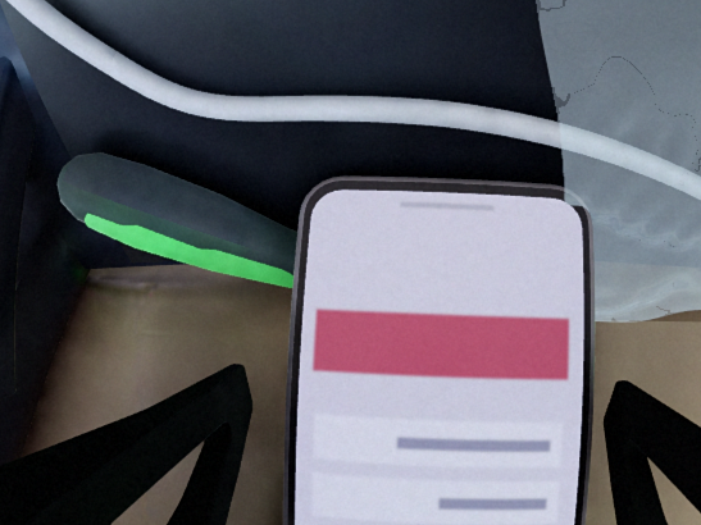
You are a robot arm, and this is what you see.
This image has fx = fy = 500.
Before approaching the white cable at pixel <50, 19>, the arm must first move 8.6 centimeters left and 9.3 centimeters up.
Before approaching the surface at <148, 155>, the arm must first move 8.1 centimeters left and 5.1 centimeters up.
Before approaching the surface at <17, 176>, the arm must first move 12.1 centimeters left and 5.3 centimeters up.
